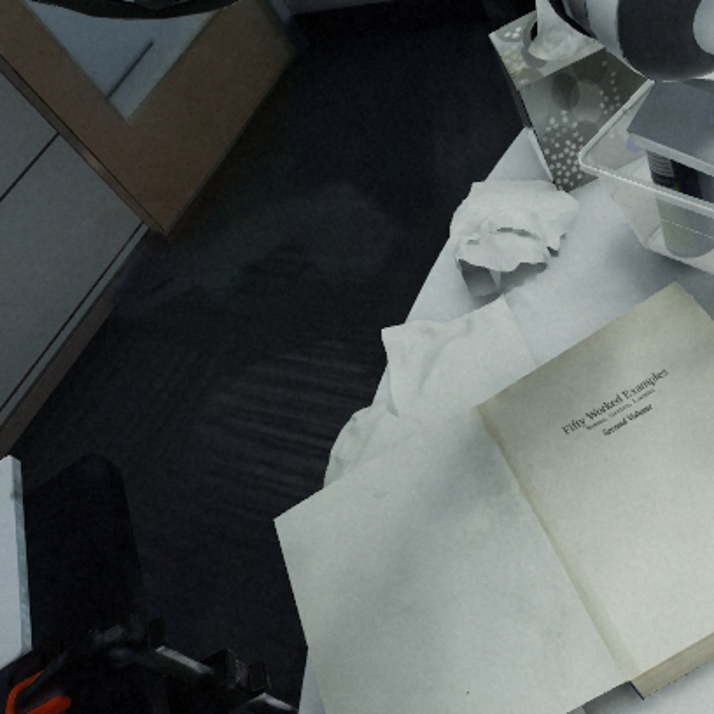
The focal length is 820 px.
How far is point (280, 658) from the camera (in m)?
1.482
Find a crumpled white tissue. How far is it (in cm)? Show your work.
Location: (492, 210)
Edges: (450, 238), (559, 238)
Size in pixels = 559 - 450 = 109 px
Physical size: about 10.2 cm
Depth = focal length * physical size / size in pixels = 820 * 10.2 / 109 = 76.7 cm
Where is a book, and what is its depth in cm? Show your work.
Location: (475, 553)
Edges: (472, 408), (643, 699)
Size in pixels = sqrt((643 - 472)^2 + (699 - 408)^2) = 338 px
Physical size: about 24.2 cm
Depth = focal length * physical size / size in pixels = 820 * 24.2 / 338 = 58.7 cm
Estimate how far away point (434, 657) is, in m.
0.523
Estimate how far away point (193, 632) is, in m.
1.594
